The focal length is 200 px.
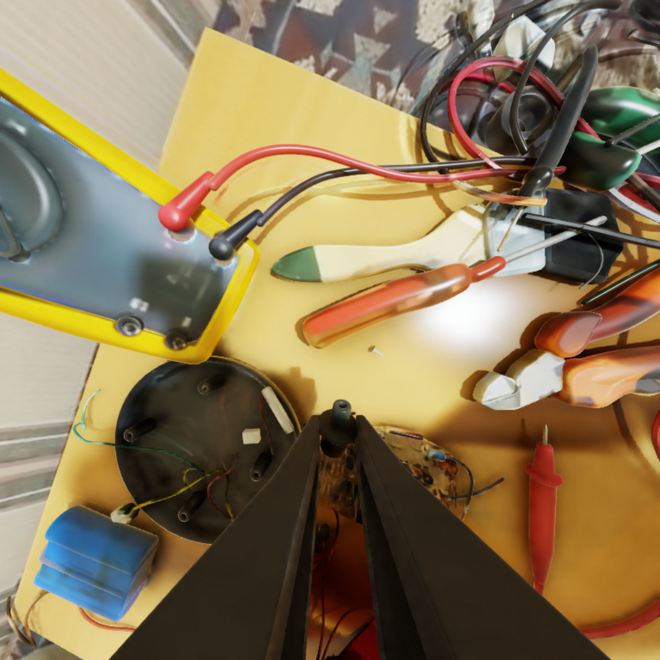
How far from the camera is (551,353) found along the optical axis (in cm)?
10.5

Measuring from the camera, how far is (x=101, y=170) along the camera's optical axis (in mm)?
76

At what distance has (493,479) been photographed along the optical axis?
12.4cm

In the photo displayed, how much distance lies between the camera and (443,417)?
0.124 metres

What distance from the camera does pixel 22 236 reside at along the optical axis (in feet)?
0.233

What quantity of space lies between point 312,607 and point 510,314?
0.231 meters

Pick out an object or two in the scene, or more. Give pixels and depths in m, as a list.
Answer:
- red test probe [544, 540]: 0.114 m
- orange-red handled screwdriver [405, 300]: 0.100 m
- black knob [334, 429]: 0.073 m
- orange handled side cutters [540, 369]: 0.106 m
- yellow multimeter [104, 231]: 0.080 m
- blue battery pack [94, 571]: 0.130 m

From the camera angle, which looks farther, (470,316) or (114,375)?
(114,375)

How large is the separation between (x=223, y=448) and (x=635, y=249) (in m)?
0.263

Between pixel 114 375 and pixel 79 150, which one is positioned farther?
pixel 114 375

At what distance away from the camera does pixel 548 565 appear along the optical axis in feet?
0.381

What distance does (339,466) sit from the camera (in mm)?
127

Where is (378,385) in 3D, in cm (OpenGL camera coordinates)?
(3.0, -3.4, -12.5)

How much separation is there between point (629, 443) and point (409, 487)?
0.175m

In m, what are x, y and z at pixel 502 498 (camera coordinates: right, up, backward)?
(0.105, -0.103, -0.125)

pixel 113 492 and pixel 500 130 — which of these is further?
pixel 113 492

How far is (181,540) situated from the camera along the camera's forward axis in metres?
0.145

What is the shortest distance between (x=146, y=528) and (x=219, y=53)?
0.311 m
